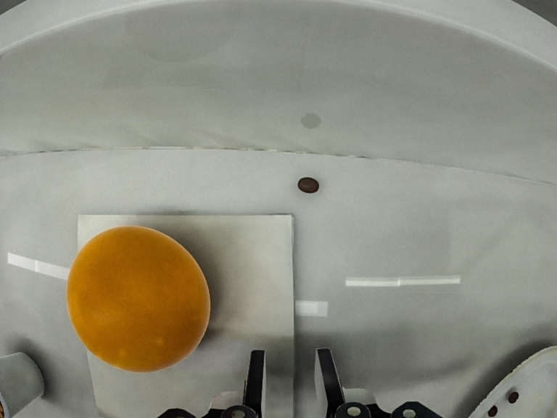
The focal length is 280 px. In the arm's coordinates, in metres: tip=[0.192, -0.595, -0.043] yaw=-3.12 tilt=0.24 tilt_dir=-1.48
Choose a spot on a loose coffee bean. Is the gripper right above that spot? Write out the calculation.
Loose coffee bean: at (305, 182)
Spot straight below the gripper: (290, 358)
Offset right in the image: about 0.007 m
Offset up in the image: about 0.087 m
Image right, in the arm's axes = (cos(yaw), sin(yaw)) = (cos(-3.12), sin(-3.12)) = (-1.000, -0.022)
Image up, in the arm's axes = (-sin(yaw), cos(yaw)) = (0.022, -1.000)
Move = offset right * image right + offset up * image up = 0.007 * (-1.000, -0.022) + 0.087 * (0.022, -1.000) = (-0.005, -0.087) m
Goal = tip + move = (0.192, -0.595) + (-0.005, -0.087) = (0.187, -0.682) m
Distance to move = sqrt((-0.005)^2 + (-0.087)^2) = 0.087 m
Lined up (within 0.02 m)? 0.087 >= 0.02, so no
